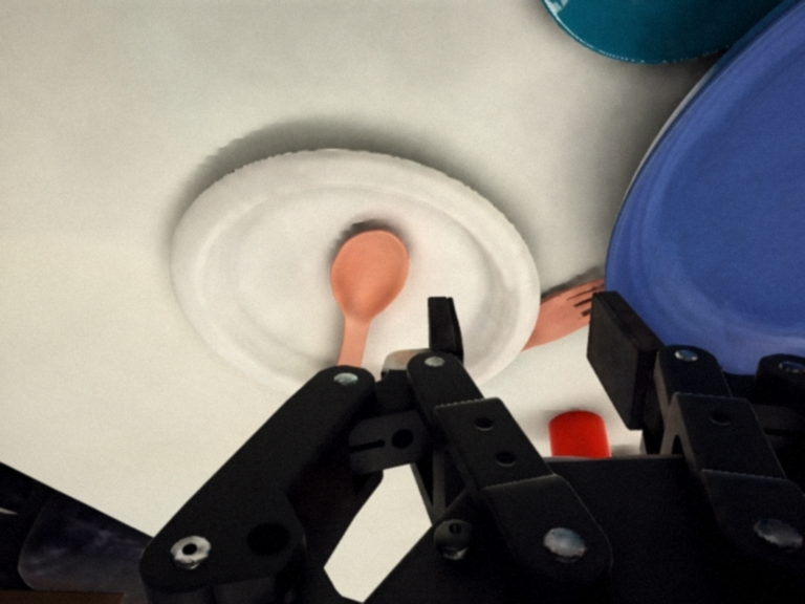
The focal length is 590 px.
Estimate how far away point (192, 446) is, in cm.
43.6
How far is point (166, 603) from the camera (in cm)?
7.6
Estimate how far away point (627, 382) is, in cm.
14.0
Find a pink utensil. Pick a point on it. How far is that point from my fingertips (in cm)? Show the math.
Where the fingertips would meet: pixel (522, 318), depth ≈ 17.1 cm
Pink utensil: pixel (375, 284), depth ≈ 29.1 cm
Ahead = object depth − fingertip depth = 29.1 − 17.1 = 12.0 cm
Right of the fingertips ≈ -4.8 cm
Down from the fingertips ≈ -1.3 cm
Distance = √(ahead² + right² + down²) = √(12.0² + (-4.8)² + (-1.3)²) = 13.0 cm
